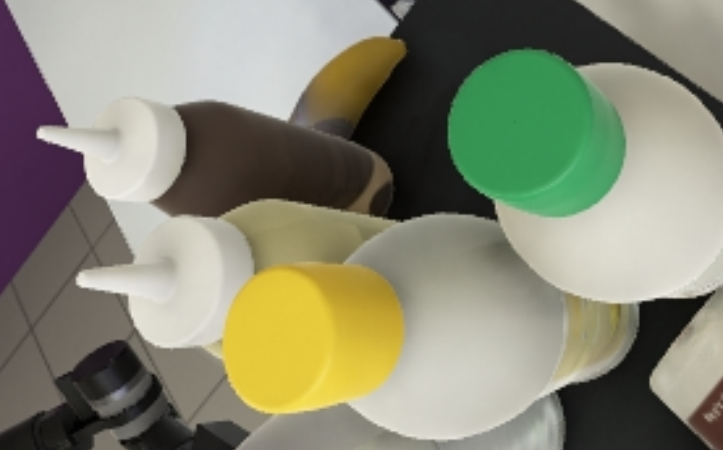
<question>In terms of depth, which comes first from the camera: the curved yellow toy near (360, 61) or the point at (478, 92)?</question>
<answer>I'd say the point at (478, 92).</answer>
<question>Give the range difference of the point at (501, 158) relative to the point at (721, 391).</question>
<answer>Roughly -12.4 cm.</answer>
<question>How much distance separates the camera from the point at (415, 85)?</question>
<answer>45.5 cm.</answer>
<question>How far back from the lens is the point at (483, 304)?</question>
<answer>Looks like 19.7 cm.</answer>
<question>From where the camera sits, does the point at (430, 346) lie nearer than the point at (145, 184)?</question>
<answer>Yep</answer>
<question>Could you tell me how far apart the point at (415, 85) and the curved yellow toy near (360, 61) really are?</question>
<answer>Estimated: 4.3 cm.</answer>
